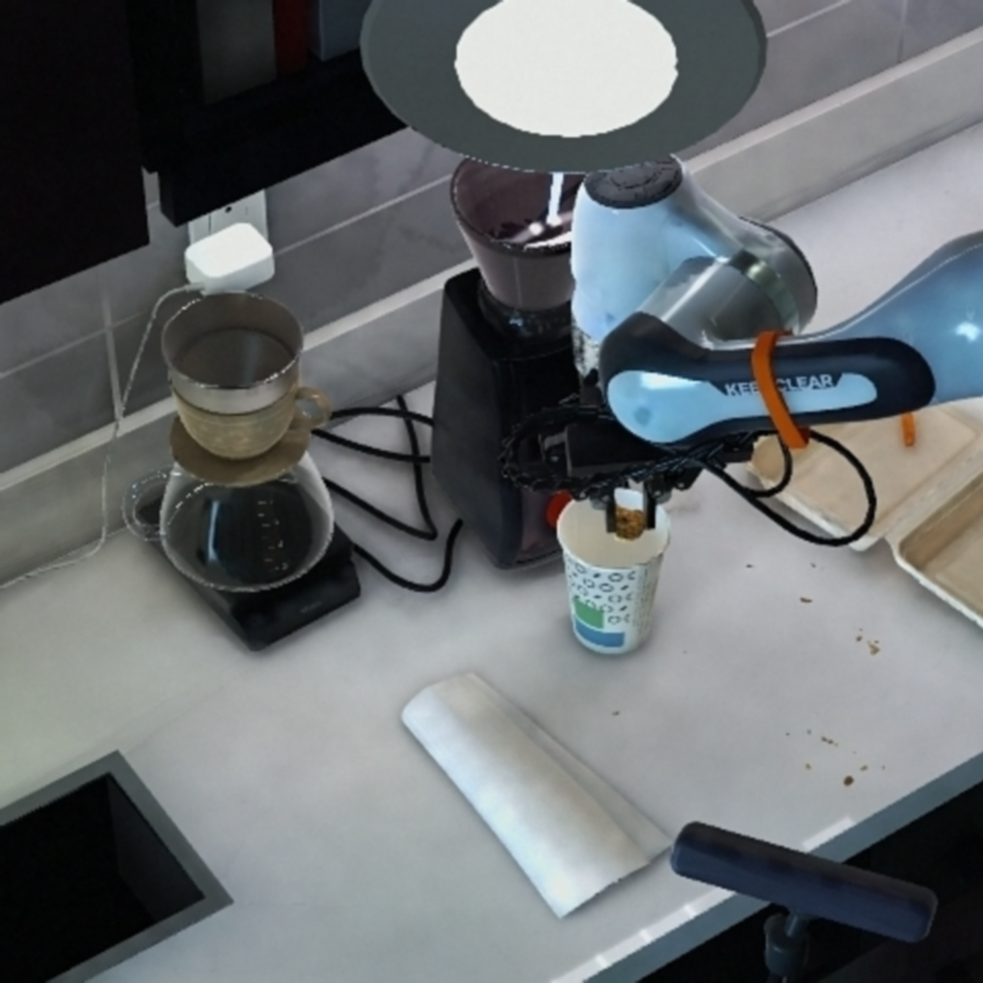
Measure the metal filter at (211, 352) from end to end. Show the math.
Physical span ≈ 10.7 cm
Endpoints: (162, 352), (301, 352)
Apparent span = 301 − 162 = 139 px
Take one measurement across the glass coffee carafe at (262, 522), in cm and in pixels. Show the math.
Physical span ≈ 15.7 cm
Endpoints: (137, 534), (333, 516)
Apparent span = √((333 − 137)² + (534 − 516)²) = 197 px
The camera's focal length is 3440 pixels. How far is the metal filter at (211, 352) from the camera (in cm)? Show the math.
Depth = focal length × physical span / apparent span = 3440 × 10.7 / 139 = 264.8 cm
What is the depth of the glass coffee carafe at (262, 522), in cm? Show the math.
Depth = focal length × physical span / apparent span = 3440 × 15.7 / 197 = 274.2 cm
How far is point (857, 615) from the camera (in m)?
2.78
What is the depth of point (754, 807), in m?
2.64
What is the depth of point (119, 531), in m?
2.82
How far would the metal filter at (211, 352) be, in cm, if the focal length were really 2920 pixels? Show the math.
Depth = focal length × physical span / apparent span = 2920 × 10.7 / 139 = 224.8 cm
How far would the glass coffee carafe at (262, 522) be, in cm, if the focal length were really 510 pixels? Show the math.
Depth = focal length × physical span / apparent span = 510 × 15.7 / 197 = 40.6 cm
